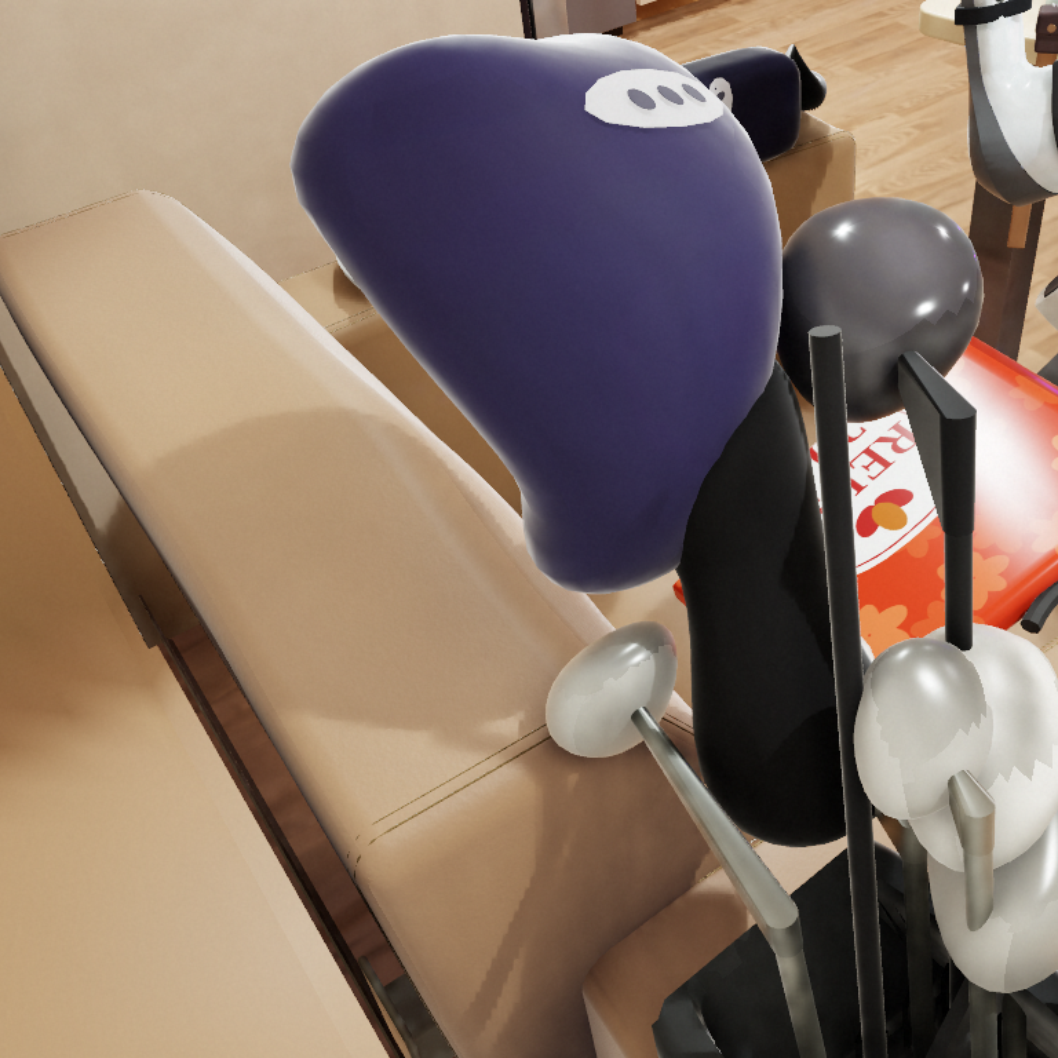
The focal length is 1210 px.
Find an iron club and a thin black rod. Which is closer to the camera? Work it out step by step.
Iron club: at (905, 756), depth ≈ 38.5 cm
Thin black rod: at (867, 973), depth ≈ 45.6 cm
Depths: 38.5 < 45.6
Closer: iron club
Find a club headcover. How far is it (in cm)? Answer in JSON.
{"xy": [437, 160], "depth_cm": 35.8}
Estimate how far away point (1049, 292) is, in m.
0.950
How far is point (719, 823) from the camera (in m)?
0.411
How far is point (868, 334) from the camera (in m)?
0.404
